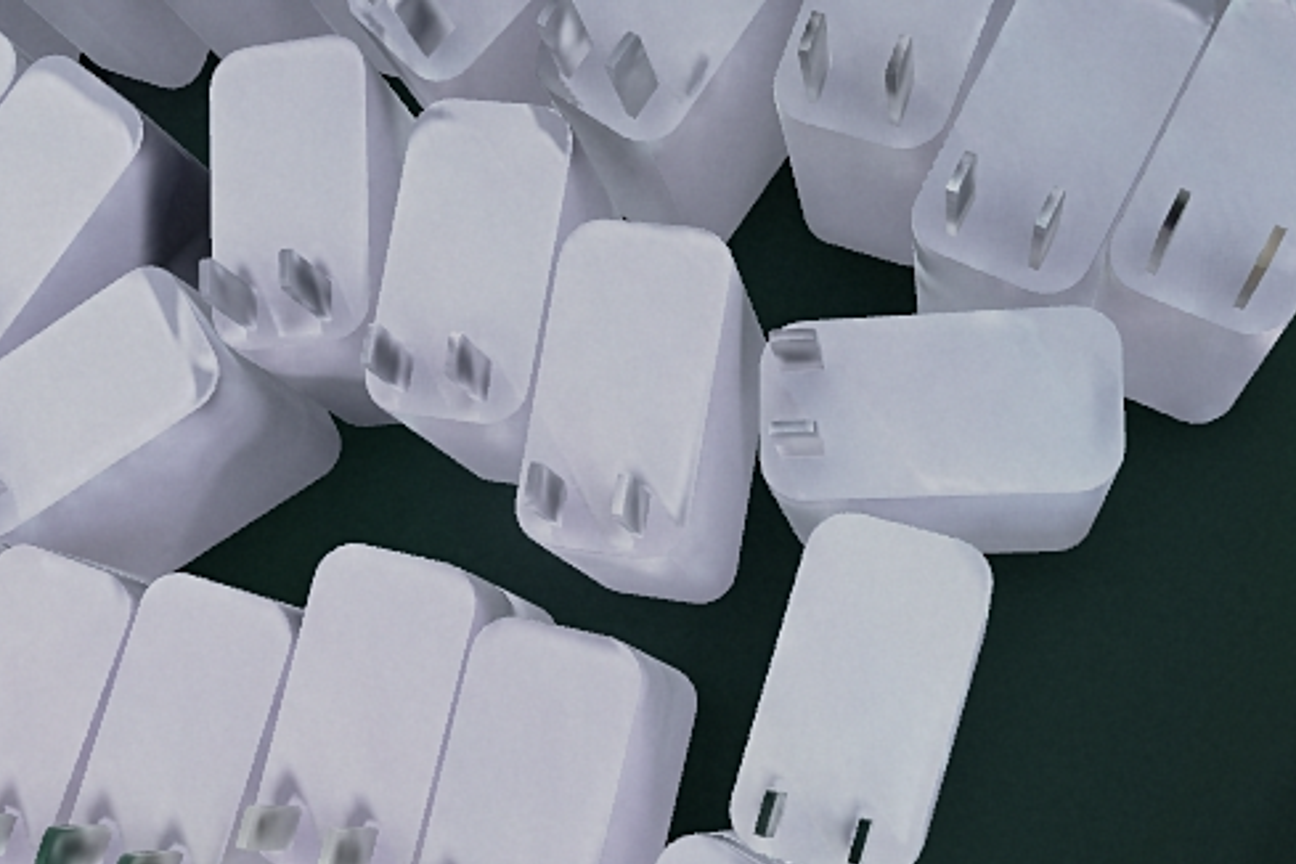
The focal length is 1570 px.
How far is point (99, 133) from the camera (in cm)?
25.9
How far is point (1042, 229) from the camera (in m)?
0.208
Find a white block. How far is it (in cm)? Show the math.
Pixel: (1003, 406)
Opposite edges: (761, 429), (1123, 429)
Apparent size = 1123 − 761 = 362 px
Physical size ≈ 5.1 cm
Depth = focal length × physical size ÷ apparent size = 1570 × 5.1 ÷ 362 = 22.1 cm
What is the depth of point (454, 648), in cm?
23.6
